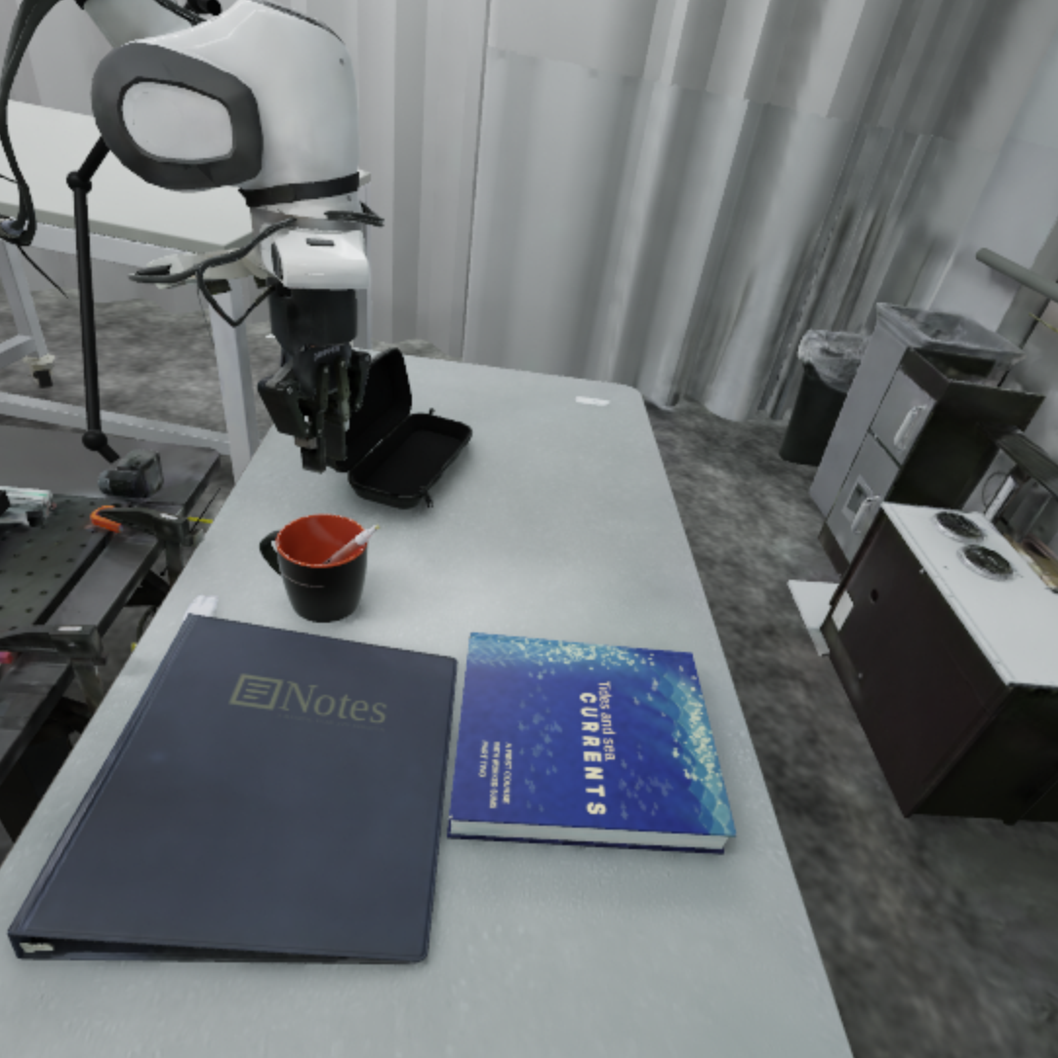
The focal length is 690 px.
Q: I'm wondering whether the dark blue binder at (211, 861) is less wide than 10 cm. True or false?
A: false
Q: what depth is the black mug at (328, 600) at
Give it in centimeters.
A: 70.2 cm
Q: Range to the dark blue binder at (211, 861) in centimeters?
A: 49.4 cm
